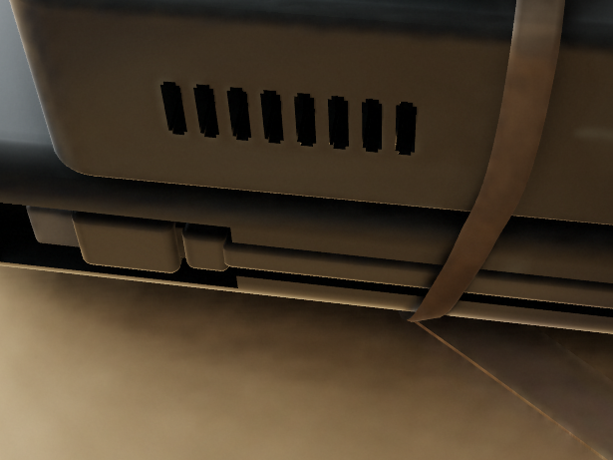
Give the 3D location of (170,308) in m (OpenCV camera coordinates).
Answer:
(-0.019, 0.011, 0.189)

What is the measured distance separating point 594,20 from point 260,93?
3.7 cm

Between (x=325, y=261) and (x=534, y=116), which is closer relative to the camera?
(x=534, y=116)

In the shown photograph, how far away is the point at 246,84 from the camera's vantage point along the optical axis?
0.146 metres

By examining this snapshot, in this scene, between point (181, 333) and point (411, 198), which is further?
point (181, 333)

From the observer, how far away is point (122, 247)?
174 millimetres

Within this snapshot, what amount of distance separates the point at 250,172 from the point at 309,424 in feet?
0.126

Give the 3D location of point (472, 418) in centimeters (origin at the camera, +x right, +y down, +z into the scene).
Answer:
(2.2, 2.5, 17.8)

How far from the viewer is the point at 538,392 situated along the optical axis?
7.05 inches

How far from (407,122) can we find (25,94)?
0.051 metres

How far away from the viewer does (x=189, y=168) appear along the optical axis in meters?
0.159

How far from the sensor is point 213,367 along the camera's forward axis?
0.601 ft

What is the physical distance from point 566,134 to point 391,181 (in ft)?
0.072

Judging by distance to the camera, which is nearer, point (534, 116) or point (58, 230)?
point (534, 116)

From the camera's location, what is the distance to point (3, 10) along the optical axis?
0.594ft

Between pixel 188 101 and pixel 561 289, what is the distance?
0.173 ft

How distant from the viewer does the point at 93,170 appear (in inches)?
6.40

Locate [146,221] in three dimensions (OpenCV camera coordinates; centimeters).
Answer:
(-2.0, -0.1, 16.9)

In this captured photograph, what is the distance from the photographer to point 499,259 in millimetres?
164

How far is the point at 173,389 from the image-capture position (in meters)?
0.181
